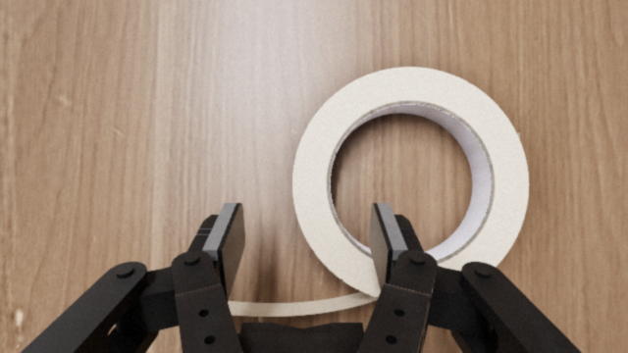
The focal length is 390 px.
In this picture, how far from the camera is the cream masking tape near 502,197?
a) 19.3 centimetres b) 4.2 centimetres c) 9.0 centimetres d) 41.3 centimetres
a

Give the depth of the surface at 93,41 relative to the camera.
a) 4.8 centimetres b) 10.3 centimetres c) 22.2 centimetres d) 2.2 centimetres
c

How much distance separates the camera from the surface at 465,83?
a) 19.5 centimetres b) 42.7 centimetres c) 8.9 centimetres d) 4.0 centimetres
a

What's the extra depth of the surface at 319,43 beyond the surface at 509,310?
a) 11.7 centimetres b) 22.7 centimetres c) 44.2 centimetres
a

